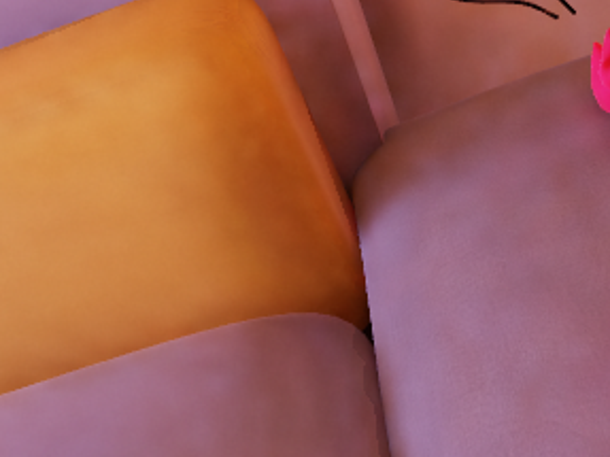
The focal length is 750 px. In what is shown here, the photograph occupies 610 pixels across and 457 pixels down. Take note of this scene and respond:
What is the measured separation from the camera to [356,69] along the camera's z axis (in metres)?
1.051

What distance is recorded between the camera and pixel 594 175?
2.829 feet

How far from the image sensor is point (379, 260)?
3.177ft

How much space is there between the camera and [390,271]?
36.69 inches

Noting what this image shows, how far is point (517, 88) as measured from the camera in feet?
3.552

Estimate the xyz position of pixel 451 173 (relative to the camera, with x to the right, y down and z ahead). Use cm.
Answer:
(19.4, -7.3, 98.3)

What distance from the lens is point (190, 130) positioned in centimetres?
89.6

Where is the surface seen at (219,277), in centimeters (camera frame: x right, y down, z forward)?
(-11.5, 6.6, 104.7)

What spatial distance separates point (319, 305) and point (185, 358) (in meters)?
0.228

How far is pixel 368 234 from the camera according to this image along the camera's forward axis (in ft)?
3.375

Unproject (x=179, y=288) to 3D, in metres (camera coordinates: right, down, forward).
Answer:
(-0.171, 0.081, 1.057)

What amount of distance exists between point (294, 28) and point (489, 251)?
1.337ft

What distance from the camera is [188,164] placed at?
3.032 feet

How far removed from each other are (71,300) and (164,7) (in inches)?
16.51

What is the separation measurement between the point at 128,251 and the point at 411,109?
0.738 metres

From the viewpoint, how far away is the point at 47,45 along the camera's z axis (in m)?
0.980

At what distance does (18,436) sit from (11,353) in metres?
0.221
